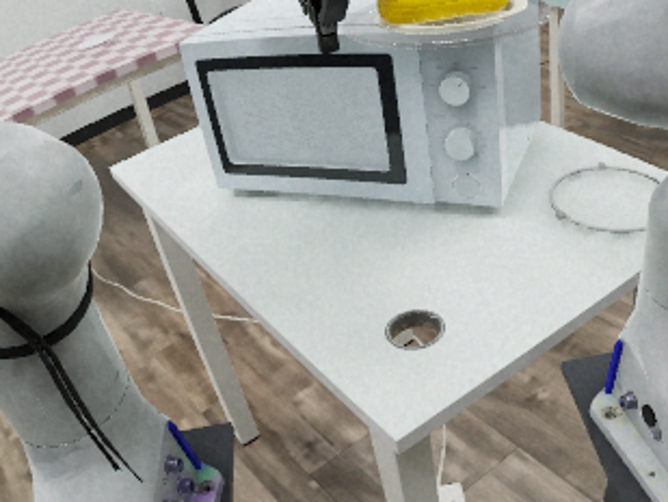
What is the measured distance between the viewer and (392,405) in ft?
2.166

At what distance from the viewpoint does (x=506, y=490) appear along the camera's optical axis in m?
1.399

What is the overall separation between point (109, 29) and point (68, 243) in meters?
2.389

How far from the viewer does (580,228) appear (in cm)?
85.2

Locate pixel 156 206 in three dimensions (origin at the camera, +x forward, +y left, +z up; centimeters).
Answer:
(111.3, 29.0, 7.7)

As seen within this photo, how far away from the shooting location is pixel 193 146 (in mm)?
1292

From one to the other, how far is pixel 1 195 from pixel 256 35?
0.614 metres

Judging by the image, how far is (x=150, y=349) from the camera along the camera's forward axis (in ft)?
6.707

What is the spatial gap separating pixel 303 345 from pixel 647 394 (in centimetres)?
37.6

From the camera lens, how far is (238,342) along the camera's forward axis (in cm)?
198.8

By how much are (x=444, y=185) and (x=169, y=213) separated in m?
0.443

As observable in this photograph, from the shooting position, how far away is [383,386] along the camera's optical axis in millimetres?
685

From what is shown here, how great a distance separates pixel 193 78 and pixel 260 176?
0.580ft

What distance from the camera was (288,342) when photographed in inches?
30.46

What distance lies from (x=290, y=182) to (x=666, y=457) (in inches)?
26.06

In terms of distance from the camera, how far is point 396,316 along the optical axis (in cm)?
76.8

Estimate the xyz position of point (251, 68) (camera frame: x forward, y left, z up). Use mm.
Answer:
(922, 114, 250)

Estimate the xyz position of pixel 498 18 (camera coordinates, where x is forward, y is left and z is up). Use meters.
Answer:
(0.720, -0.173, 0.259)
